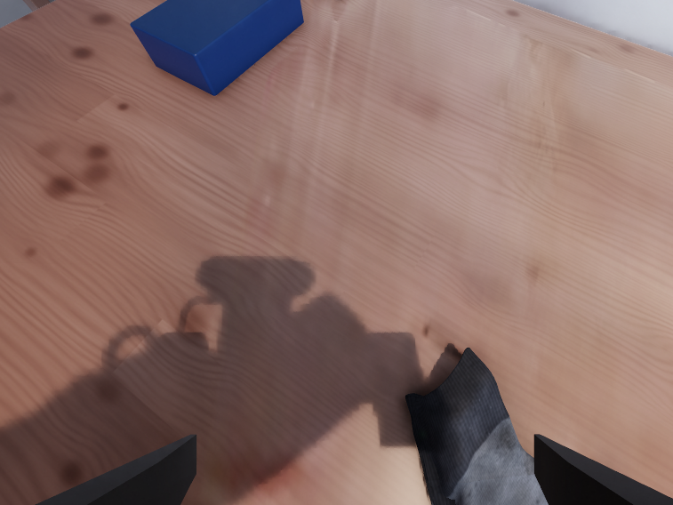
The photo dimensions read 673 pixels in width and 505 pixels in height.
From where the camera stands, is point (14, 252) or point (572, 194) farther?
point (14, 252)

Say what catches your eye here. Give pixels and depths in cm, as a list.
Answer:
- blue rectangular block (231, 33): 32.1 cm

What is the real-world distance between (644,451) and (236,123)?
0.41 metres

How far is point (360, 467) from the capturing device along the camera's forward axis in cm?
20.1

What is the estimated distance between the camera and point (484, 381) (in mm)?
181

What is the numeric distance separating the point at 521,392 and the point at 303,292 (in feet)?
0.54

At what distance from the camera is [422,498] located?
7.50 inches

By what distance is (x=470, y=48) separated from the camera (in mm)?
349

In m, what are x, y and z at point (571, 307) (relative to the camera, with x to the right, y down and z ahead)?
(0.176, 0.040, 0.224)

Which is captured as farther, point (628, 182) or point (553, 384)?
point (628, 182)

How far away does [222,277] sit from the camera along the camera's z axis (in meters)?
0.26

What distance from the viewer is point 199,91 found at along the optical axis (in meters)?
0.35

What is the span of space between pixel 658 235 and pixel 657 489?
0.605 feet

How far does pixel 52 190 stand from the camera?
1.018ft

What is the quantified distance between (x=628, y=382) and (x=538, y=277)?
0.287 feet

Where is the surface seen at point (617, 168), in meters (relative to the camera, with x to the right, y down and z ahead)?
(0.261, -0.078, 0.268)

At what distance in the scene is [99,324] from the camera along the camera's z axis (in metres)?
0.26

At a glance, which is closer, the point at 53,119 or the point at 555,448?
the point at 555,448
